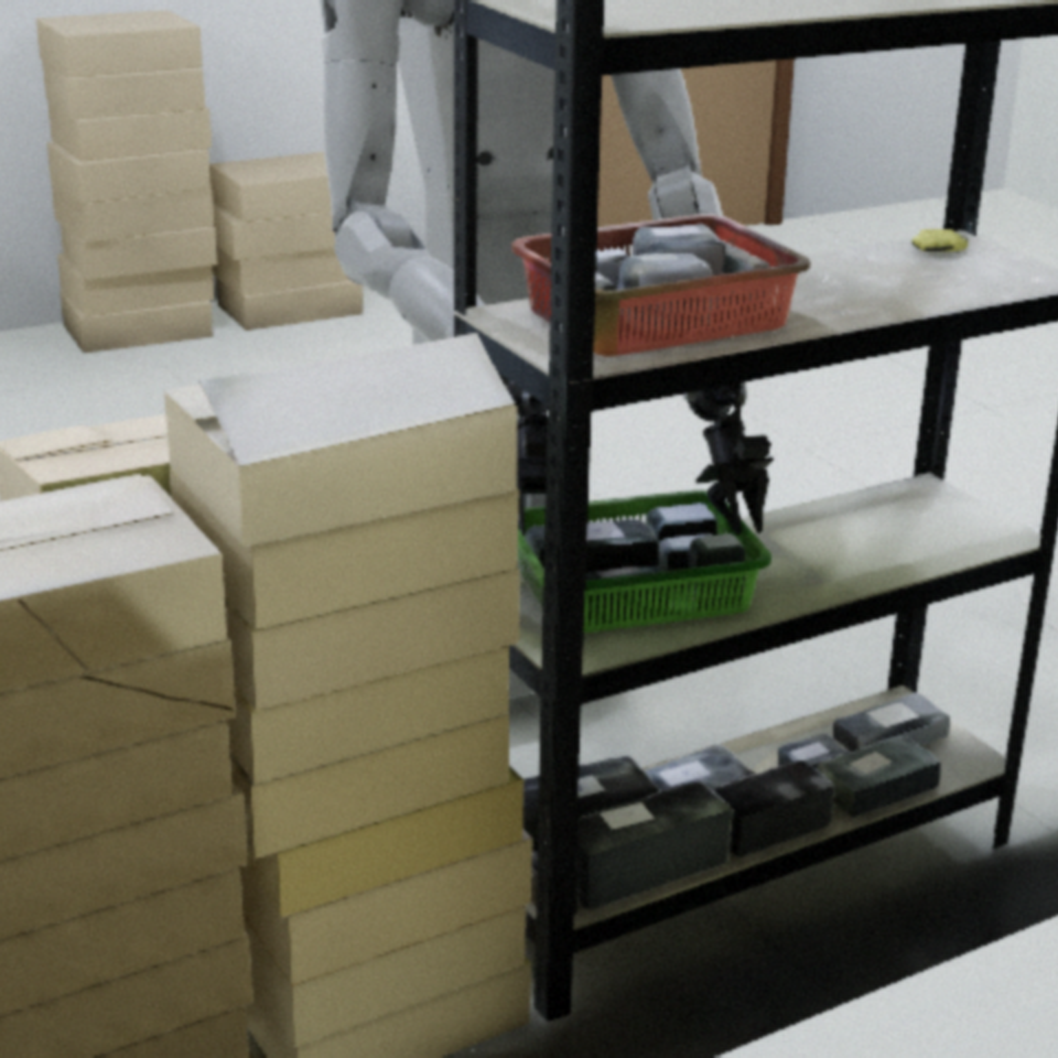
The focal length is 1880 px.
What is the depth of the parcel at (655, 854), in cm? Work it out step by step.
True size ≈ 13.1 cm
Endpoints: (637, 800), (665, 885)
Size in the image = sqrt((665 - 637)^2 + (885 - 800)^2) = 89 px
Distance = focal length * true size / size in the image = 1880 * 13.1 / 89 = 276.7 cm
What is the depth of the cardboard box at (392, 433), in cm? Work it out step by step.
True size ≈ 42.1 cm
Endpoints: (172, 471), (515, 413)
Size in the image = sqrt((515 - 172)^2 + (471 - 413)^2) = 348 px
Distance = focal length * true size / size in the image = 1880 * 42.1 / 348 = 227.4 cm
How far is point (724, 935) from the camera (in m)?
2.93
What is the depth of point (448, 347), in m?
2.30
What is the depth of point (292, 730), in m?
2.29
